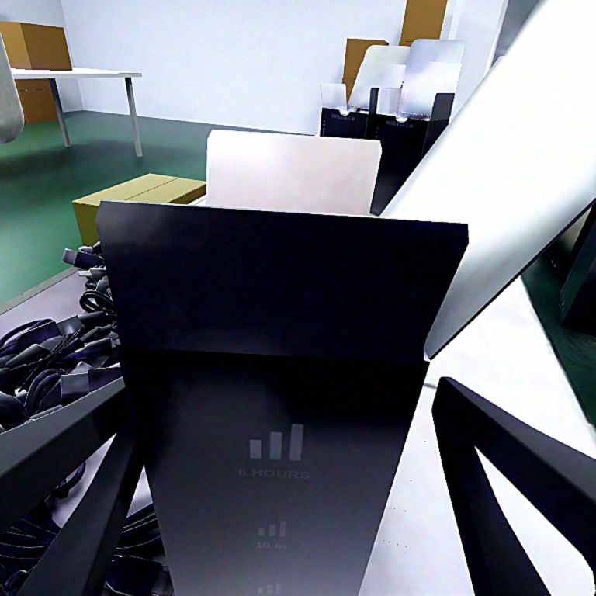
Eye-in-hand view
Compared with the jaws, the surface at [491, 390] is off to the right.
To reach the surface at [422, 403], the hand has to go right.
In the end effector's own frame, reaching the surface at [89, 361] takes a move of 128 millimeters to the left, 66 millimeters down and 94 millimeters forward.
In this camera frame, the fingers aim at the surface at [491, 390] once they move down.
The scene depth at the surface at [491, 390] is 231 millimeters.
